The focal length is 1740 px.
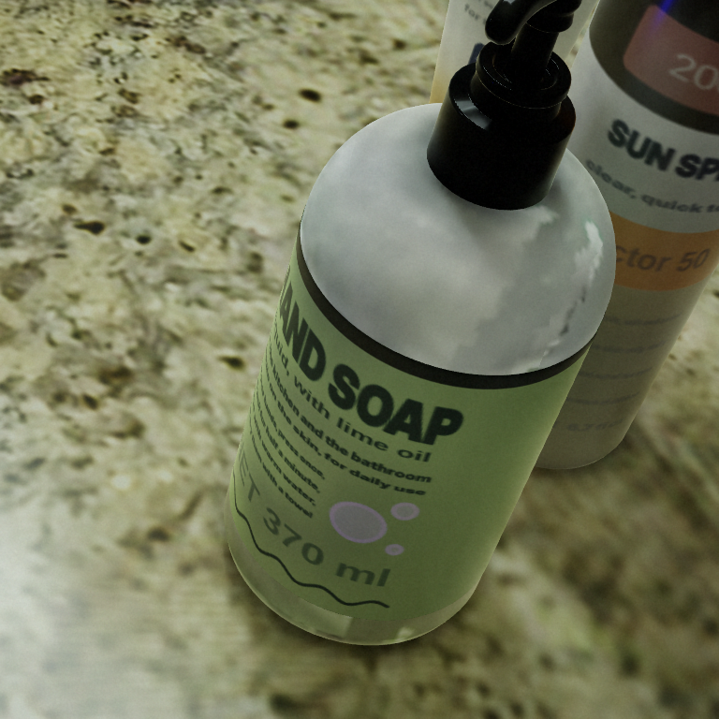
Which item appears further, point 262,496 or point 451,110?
point 262,496

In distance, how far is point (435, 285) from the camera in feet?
1.103

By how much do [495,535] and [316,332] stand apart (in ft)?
0.253

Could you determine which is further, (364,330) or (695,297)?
(695,297)

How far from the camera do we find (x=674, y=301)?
0.428m

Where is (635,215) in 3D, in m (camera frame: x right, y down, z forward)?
(0.064, -0.033, 0.404)

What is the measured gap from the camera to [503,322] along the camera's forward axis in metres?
0.339

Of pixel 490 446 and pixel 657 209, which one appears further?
pixel 657 209

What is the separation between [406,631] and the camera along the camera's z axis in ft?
1.360

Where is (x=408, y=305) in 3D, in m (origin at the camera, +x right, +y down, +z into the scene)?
(0.010, -0.010, 0.339)

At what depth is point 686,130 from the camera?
384mm

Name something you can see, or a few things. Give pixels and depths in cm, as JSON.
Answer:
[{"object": "green soap bottle", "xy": [361, 528], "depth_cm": 38.3}]

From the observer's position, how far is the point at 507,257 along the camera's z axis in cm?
33.7

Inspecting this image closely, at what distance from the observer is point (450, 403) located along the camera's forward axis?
35.2cm

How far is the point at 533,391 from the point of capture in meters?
0.356

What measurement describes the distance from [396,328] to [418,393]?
1.6 centimetres

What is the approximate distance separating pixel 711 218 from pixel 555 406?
0.068 meters
